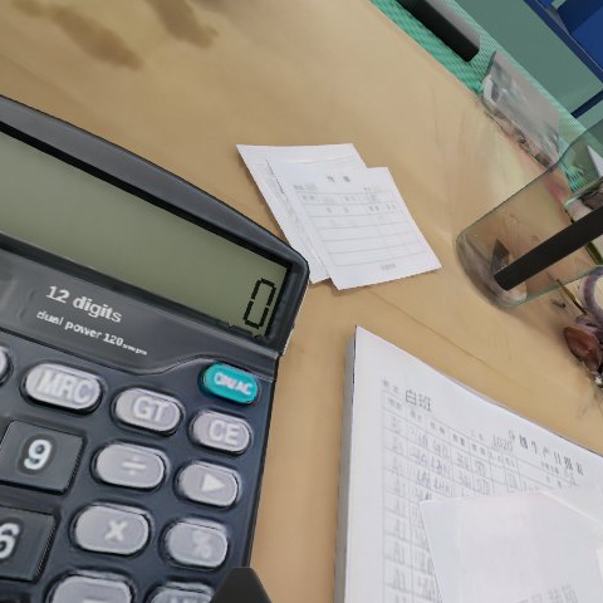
The small white printed slip at (357, 215), left or right of the fingertips, and how much (cm)? No need to be exact.
Right: 7cm
What lateral correction lines the TCP up with the paper slip at (266, 181) (cm)? No need to be exact.
Right: 1cm
What side-to-side motion aligns the claw with the clear bottle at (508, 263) (cm)? No need to be exact.
Right: 16cm
fingers to pixel (467, 538) how far
Give it in cm. No need to be exact.
13cm
